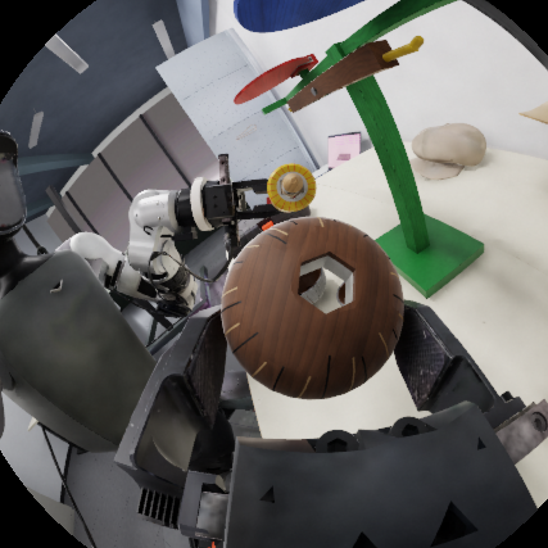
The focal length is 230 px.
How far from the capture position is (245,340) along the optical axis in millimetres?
64

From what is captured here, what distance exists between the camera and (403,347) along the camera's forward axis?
0.254 feet

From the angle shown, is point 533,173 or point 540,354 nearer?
point 540,354

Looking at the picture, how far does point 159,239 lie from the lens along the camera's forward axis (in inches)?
10.32

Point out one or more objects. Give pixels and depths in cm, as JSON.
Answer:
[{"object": "yellow cylinder", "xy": [286, 204], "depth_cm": 15.9}, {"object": "stand", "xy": [358, 59], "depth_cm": 10.0}, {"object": "red oval disc", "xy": [281, 66], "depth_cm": 20.7}]

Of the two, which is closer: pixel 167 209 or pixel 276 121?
pixel 167 209

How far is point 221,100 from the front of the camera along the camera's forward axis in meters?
1.207

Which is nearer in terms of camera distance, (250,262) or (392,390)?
(250,262)

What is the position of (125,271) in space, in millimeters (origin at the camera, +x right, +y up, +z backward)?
(-249, 5, -336)

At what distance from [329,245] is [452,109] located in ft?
2.654

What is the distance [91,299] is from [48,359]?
0.103 m

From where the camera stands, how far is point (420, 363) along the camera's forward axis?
0.064 metres

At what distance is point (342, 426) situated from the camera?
0.196m

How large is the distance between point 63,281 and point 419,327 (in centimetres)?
32.2

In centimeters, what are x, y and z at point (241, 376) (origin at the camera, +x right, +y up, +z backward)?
(-7.8, -24.0, -50.9)

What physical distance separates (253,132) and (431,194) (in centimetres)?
132.1

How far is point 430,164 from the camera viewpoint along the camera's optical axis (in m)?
0.440

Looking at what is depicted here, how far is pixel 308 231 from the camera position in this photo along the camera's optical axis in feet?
0.217
